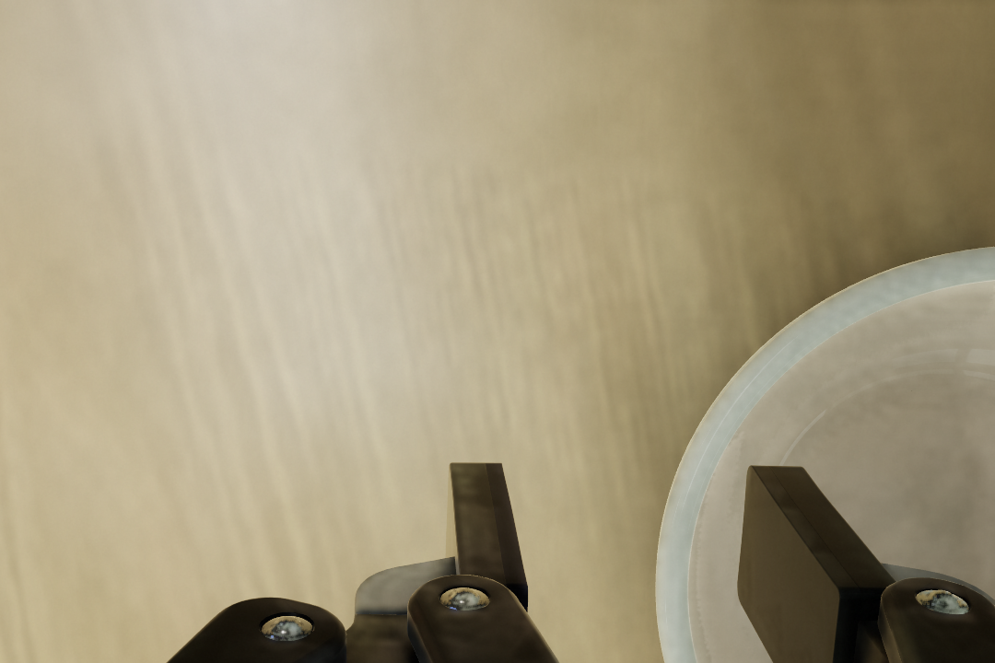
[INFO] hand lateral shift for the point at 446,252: Left 2.1 centimetres.
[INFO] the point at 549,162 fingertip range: 13.1 centimetres.
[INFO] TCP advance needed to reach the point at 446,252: 12.5 centimetres.
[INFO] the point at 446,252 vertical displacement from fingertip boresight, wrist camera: Up 1.3 centimetres.
